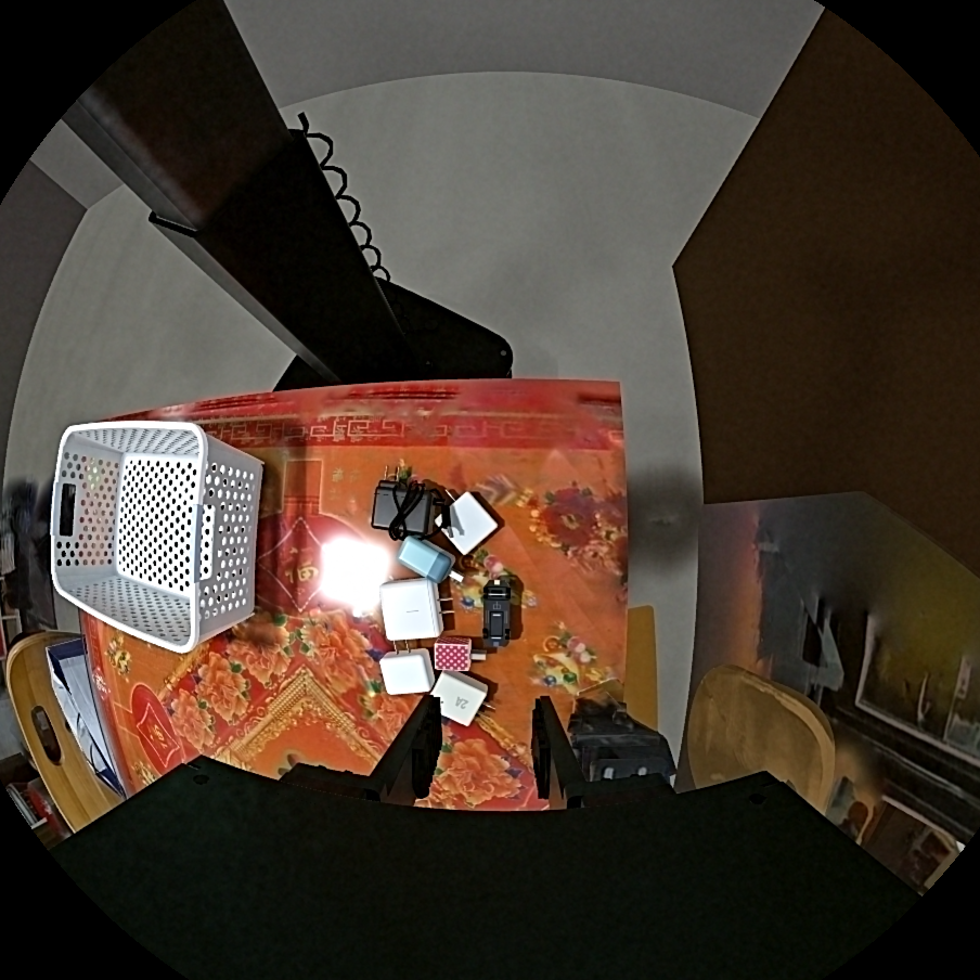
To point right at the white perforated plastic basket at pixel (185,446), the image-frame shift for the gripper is up.
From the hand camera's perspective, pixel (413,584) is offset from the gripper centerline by 32 millimetres up.
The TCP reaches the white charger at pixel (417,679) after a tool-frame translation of 76 millimetres left, 62 millimetres down and 204 millimetres forward.
